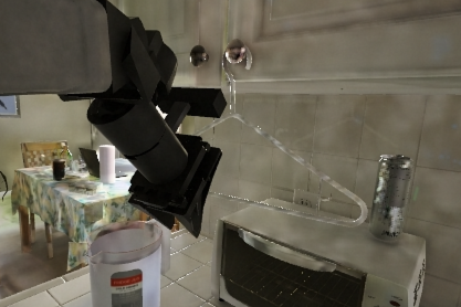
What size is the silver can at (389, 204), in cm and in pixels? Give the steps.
Physical size ~ 16.6 cm
Opposite edges: (384, 240), (397, 154)
Size in pixels = sqrt((397 - 384)**2 + (240 - 154)**2) = 87 px
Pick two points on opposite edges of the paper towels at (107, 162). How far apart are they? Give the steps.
Physical size ~ 29.7 cm
Opposite edges: (107, 144), (107, 184)
Size in pixels = 184 - 144 = 40 px
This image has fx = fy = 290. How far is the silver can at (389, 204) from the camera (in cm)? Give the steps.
Distance from the camera = focal length * physical size / size in pixels = 290 * 16.6 / 87 = 55.3 cm
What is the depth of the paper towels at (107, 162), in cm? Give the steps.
Distance from the camera = focal length * physical size / size in pixels = 290 * 29.7 / 40 = 215.3 cm
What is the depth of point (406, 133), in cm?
59.3
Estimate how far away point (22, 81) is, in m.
0.13
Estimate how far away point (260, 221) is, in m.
0.60
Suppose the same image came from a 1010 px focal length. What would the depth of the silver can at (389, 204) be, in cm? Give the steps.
Distance from the camera = focal length * physical size / size in pixels = 1010 * 16.6 / 87 = 192.7 cm
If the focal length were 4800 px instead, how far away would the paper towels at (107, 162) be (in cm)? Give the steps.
Distance from the camera = focal length * physical size / size in pixels = 4800 * 29.7 / 40 = 3564.0 cm
